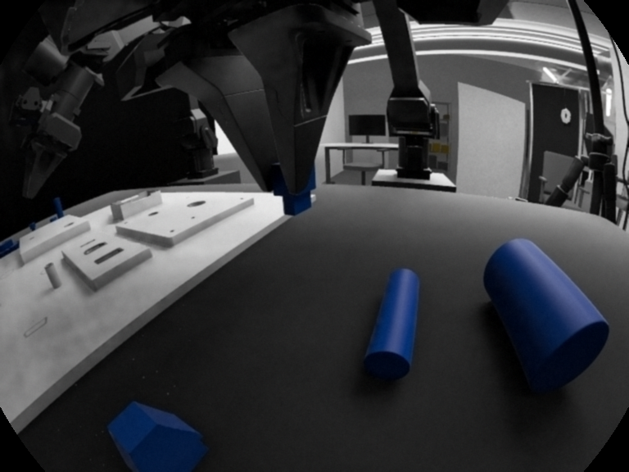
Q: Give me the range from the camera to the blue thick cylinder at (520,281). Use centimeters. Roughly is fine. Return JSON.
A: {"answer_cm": 7}
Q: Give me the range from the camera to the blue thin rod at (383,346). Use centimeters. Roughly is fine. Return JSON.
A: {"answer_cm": 7}
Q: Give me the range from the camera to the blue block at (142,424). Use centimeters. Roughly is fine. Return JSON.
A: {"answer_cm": 3}
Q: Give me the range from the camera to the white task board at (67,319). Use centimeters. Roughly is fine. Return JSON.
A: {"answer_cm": 8}
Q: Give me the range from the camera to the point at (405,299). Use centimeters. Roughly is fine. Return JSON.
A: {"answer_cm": 9}
